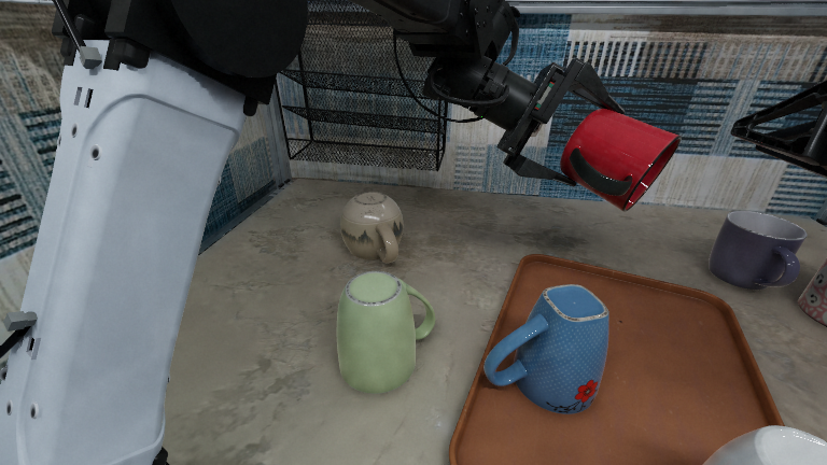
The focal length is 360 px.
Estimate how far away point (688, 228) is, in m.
0.687
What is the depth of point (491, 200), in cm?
79.4
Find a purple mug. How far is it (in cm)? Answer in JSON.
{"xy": [759, 248], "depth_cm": 49.1}
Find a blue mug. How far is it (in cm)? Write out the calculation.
Position in the image: (544, 364)
Edges: (529, 400), (585, 287)
Size in the image = sqrt((585 - 529)^2 + (400 - 287)^2) = 126 px
True size: about 12.3 cm
Distance from the camera = focal length * true size / size in the image = 360 * 12.3 / 126 = 35.1 cm
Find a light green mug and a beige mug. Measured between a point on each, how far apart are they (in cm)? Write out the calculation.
Light green mug: pixel (384, 332), depth: about 33.9 cm
Beige mug: pixel (378, 236), depth: about 55.4 cm
Offset across the image: about 9.1 cm
Depth offset = 55.4 - 33.9 = 21.5 cm
Straight-line distance = sqrt(offset across the image^2 + depth offset^2) = sqrt(9.1^2 + 21.5^2) = 23.3 cm
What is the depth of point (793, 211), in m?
0.765
